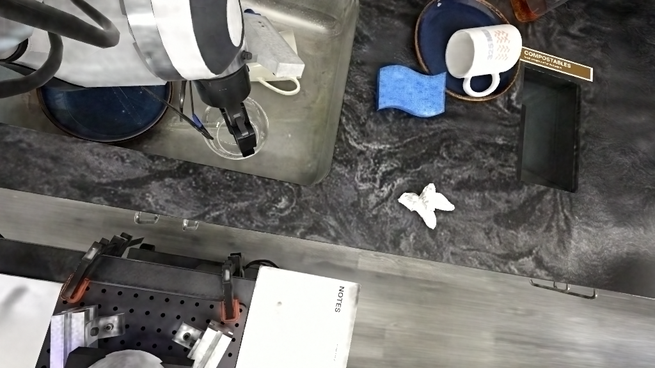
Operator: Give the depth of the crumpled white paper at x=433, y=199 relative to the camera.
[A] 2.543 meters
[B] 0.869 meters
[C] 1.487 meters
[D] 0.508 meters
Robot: D
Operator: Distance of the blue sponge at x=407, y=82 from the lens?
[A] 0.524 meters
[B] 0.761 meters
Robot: A
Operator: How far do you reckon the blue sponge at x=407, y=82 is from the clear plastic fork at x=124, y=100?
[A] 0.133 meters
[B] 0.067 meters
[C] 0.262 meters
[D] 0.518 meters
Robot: D
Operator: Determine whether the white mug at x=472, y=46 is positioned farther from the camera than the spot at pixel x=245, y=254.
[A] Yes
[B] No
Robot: B
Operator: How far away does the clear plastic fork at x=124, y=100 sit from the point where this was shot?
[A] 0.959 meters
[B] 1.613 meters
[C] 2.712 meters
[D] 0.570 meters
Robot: D
